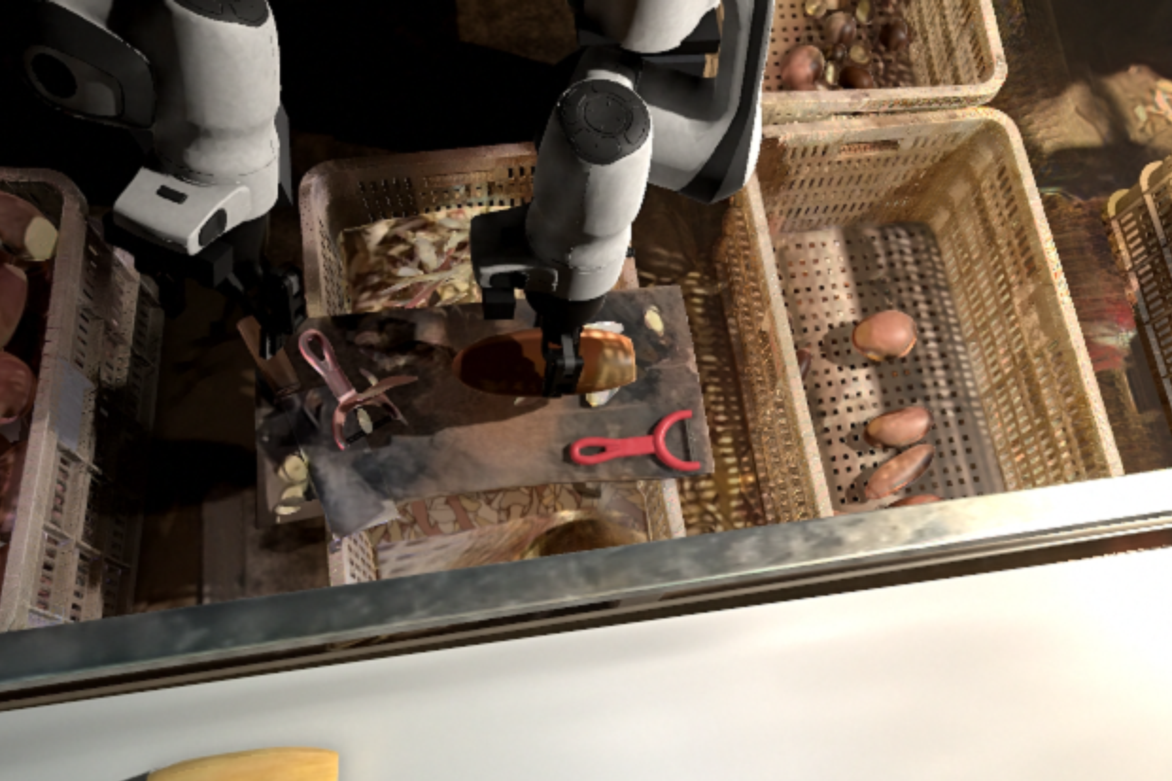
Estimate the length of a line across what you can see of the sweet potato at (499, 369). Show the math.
Physical size: about 6.0 cm
Edge pixels: (499, 335), (499, 395)
Apparent size = 395 - 335 = 60 px
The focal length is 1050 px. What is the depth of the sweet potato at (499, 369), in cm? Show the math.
Distance = focal length * physical size / apparent size = 1050 * 6.0 / 60 = 105.0 cm
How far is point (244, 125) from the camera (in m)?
0.770
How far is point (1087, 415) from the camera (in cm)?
123.9
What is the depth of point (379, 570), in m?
1.222
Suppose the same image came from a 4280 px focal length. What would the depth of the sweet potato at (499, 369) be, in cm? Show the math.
Distance = focal length * physical size / apparent size = 4280 * 6.0 / 60 = 428.0 cm
